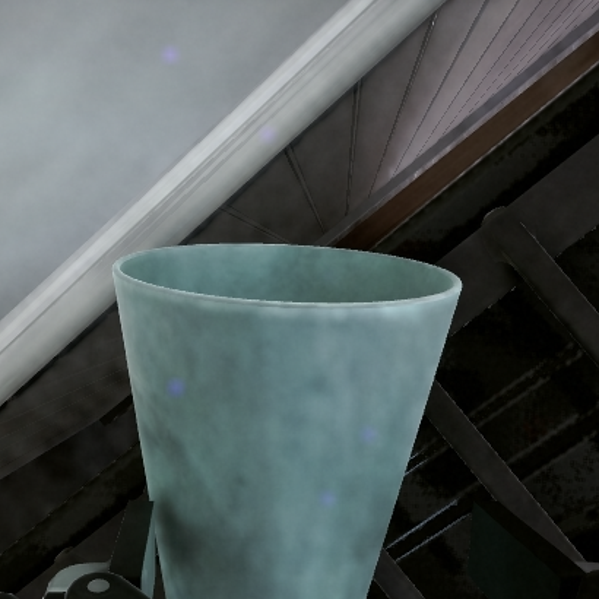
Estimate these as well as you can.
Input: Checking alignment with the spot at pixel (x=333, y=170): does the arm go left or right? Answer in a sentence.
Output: Relative to my fingers, the spot at pixel (x=333, y=170) is on my right.
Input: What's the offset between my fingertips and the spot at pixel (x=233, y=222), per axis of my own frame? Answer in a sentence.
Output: The gripper-frame move from the fingertips to the spot at pixel (x=233, y=222) is 9 mm to the left, 94 mm up and 208 mm forward.
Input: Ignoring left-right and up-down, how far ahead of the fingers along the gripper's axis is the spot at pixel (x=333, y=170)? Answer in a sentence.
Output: Looking down the gripper's axis, the fingertips are behind the spot at pixel (x=333, y=170) by 306 mm.
